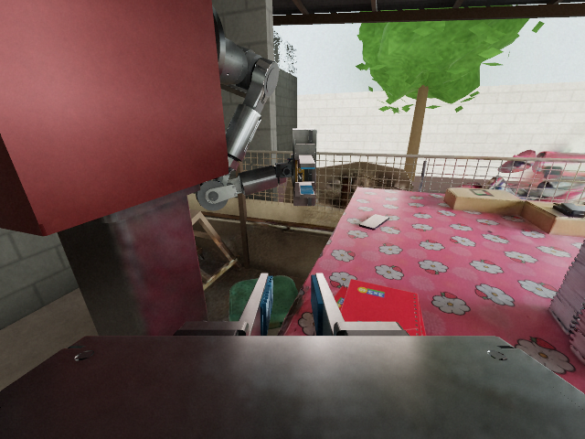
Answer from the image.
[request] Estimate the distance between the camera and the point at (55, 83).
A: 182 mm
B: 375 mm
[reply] A
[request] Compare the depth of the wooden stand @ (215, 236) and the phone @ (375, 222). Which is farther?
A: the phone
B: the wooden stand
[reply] B
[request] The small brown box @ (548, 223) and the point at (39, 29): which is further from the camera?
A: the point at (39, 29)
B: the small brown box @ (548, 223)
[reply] B
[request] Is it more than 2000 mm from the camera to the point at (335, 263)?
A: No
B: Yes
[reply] A
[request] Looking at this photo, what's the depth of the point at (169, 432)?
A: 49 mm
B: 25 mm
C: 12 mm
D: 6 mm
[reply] A
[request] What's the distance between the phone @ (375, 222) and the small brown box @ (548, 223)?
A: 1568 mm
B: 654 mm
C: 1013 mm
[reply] B
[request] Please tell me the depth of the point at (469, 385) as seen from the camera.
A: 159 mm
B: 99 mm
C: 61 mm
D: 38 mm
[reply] C
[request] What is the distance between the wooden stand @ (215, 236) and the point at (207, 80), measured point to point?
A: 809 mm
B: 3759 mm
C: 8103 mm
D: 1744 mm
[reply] D
